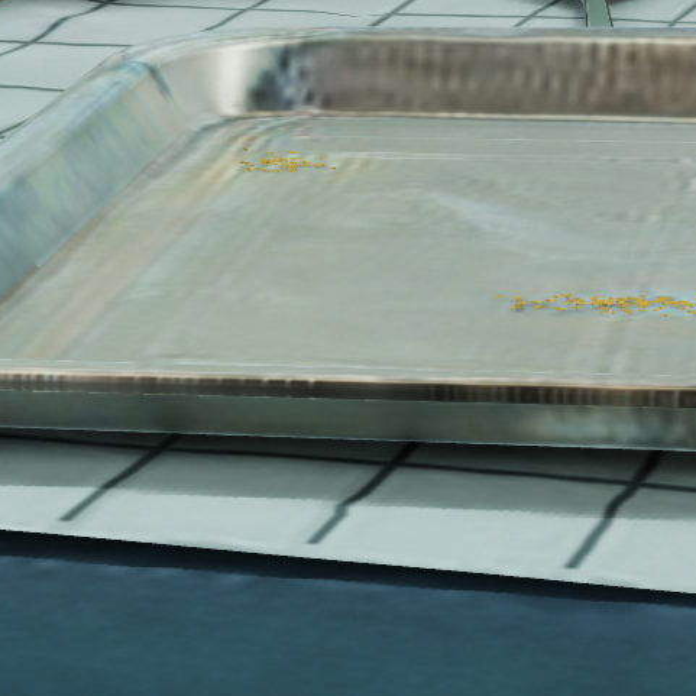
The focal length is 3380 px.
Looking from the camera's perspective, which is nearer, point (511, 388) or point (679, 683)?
point (679, 683)

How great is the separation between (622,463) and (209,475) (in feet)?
0.20

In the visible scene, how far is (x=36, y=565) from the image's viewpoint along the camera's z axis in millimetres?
478

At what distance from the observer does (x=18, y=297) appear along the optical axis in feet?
1.96

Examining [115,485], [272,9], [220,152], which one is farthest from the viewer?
[272,9]

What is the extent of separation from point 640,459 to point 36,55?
328 mm

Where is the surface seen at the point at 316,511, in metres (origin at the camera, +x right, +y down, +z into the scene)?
(-0.005, 0.024, 0.488)

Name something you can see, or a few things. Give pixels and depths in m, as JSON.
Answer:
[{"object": "silver metal tray", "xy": [647, 282], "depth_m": 0.593}]

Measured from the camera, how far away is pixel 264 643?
17.59 inches

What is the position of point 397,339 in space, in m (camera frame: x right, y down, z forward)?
(0.008, -0.001, 0.567)

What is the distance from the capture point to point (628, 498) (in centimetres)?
49.1

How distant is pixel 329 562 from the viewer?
1.559ft

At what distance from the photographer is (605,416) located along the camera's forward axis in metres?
0.50

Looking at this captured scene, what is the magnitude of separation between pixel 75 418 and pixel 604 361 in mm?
89

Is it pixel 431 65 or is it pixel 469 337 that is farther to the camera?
pixel 431 65

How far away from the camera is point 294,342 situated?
0.57 meters

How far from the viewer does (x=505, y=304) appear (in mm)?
584

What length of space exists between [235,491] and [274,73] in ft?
0.81
